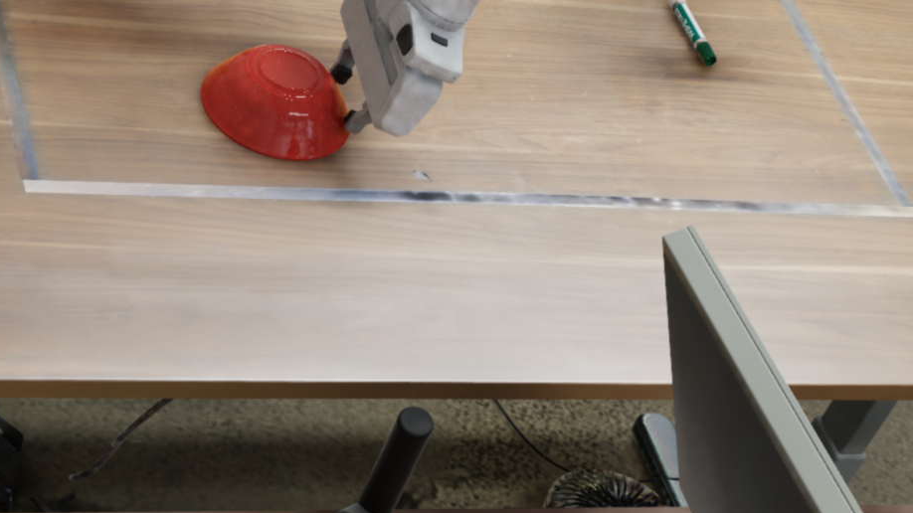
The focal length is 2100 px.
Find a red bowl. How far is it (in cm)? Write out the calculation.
Pixel: (266, 111)
Opposite edges: (246, 49), (302, 161)
Apparent size = √((302 − 246)² + (161 − 49)²) = 125 px
Real size ≈ 13.4 cm
Distance = focal length × real size ÷ apparent size = 2100 × 13.4 ÷ 125 = 225.1 cm
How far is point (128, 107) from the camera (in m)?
2.152
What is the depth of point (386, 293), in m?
2.069
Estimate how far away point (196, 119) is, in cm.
217.1
